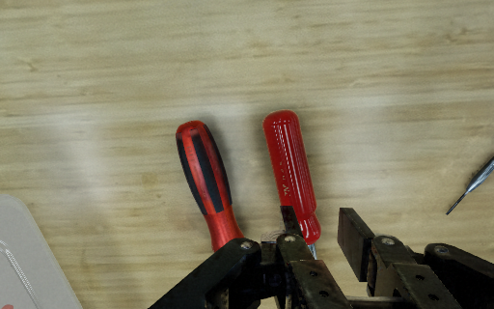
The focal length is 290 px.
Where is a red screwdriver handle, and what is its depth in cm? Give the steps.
Location: (191, 149)
Edge pixels: (191, 190), (227, 178)
Apparent span = sqrt((227 - 191)^2 + (190 - 178)^2) = 38 px
Real span: about 2.9 cm
Distance = focal length * real span / apparent span = 290 * 2.9 / 38 = 22.1 cm
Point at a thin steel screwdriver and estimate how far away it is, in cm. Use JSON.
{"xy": [480, 178], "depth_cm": 22.8}
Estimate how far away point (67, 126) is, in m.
0.239
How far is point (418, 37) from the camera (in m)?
0.213
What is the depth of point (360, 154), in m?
0.234
